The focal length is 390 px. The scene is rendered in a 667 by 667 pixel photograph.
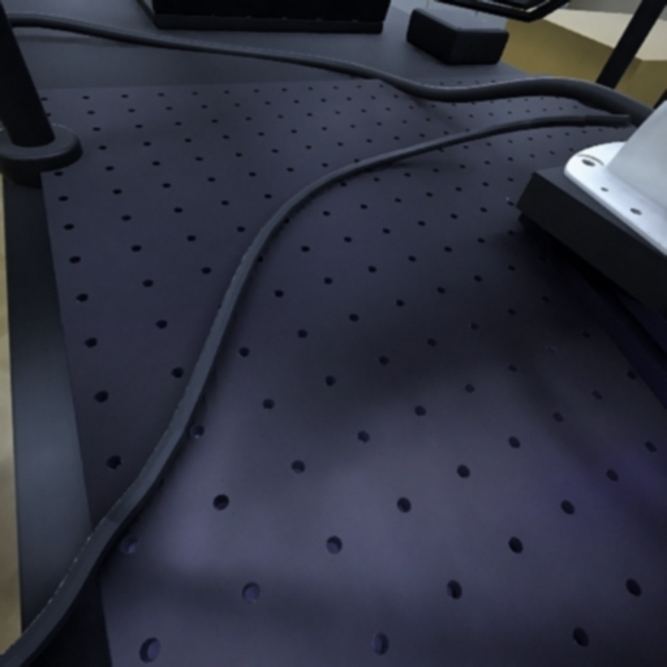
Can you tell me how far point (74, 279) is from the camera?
7.66 inches

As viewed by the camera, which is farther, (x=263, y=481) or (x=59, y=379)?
(x=59, y=379)

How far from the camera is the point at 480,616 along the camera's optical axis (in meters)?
0.126

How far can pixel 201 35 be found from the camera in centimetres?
50.9

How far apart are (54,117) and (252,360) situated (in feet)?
0.904

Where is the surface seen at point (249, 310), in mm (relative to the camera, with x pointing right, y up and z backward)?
(-43, 12, -197)

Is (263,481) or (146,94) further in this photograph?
(146,94)

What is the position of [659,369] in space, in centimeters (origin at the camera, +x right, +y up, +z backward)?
(16.3, -1.8, -19.4)

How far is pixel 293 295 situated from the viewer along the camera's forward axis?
0.683 feet

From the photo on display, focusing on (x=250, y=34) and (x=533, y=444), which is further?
(x=250, y=34)

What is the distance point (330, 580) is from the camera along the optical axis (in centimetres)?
12.7

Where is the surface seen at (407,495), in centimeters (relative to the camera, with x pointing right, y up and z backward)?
(2.8, -6.2, -14.8)

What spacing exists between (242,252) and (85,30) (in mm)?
414

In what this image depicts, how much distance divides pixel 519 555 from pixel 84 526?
6.13 inches

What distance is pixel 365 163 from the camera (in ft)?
0.981

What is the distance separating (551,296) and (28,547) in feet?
0.909

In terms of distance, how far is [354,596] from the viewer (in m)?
0.125

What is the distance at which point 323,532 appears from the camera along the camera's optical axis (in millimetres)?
136

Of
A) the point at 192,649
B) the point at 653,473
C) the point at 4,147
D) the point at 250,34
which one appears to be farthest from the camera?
the point at 250,34

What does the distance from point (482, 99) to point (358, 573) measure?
1.300 feet

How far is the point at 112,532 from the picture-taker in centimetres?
12.1

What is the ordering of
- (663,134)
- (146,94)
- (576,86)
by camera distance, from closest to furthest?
(663,134) < (576,86) < (146,94)

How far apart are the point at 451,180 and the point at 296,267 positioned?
17.5 cm
